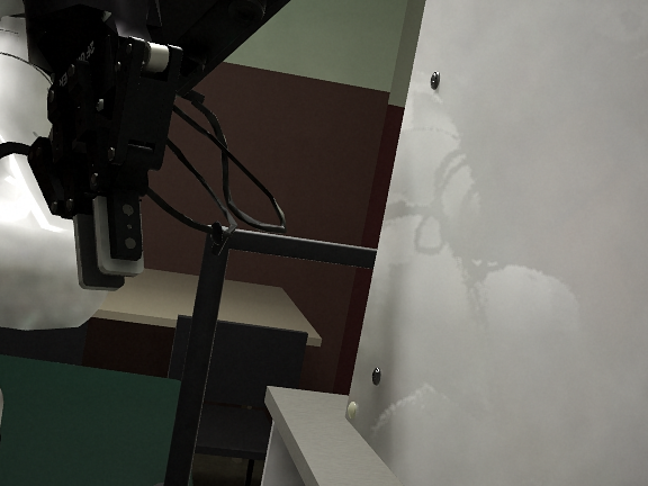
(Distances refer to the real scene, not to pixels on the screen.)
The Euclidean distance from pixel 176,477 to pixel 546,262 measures 103.4 centimetres.
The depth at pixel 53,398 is 172.7 centimetres.
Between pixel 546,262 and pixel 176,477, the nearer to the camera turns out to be pixel 546,262.
